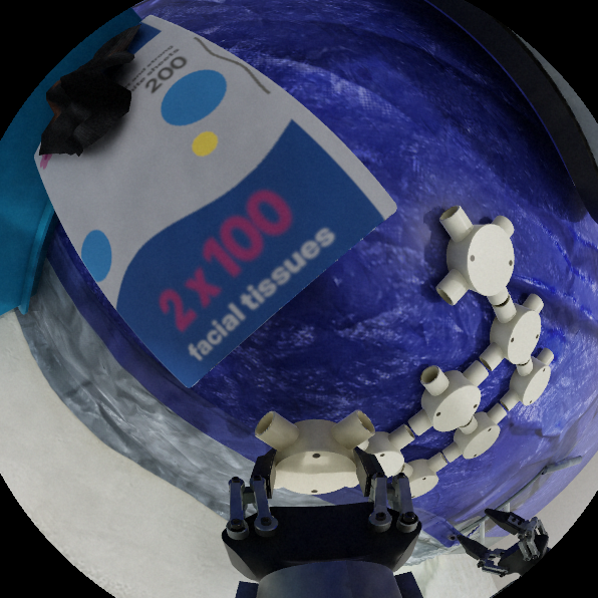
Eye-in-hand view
Camera distance of the dark crumpled cloth at 110,119? Answer in a sentence. Answer: From the look of it, the dark crumpled cloth at 110,119 is 6.7 cm from the camera.
Camera distance of pixel 227,142? Answer in a sentence. Answer: From the look of it, pixel 227,142 is 8.1 cm from the camera.
Camera distance of the white fitting at 298,444? Answer in a sentence. Answer: From the look of it, the white fitting at 298,444 is 15.0 cm from the camera.
